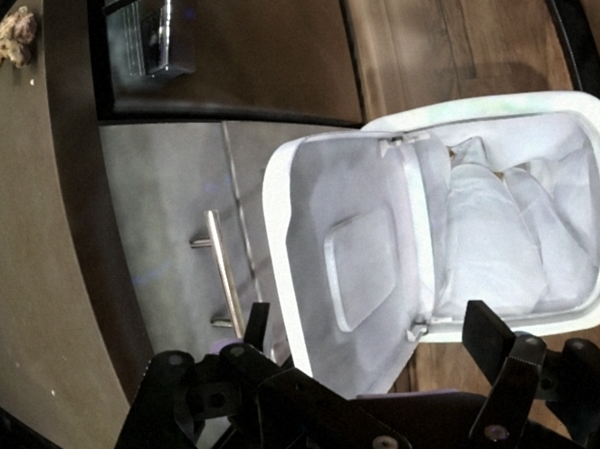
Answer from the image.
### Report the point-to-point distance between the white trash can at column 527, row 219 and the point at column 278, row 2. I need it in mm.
Around 562 millimeters.

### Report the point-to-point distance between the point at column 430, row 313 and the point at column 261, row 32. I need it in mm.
Around 455 millimeters.

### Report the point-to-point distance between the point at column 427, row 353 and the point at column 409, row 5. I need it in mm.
Around 1028 millimeters.

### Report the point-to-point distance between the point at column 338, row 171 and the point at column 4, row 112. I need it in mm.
Around 291 millimeters.

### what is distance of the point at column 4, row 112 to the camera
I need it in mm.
211 millimeters from the camera.

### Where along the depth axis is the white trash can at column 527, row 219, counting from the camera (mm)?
It's roughly 600 millimeters from the lens.

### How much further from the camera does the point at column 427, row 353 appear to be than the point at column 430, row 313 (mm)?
By about 579 millimeters.

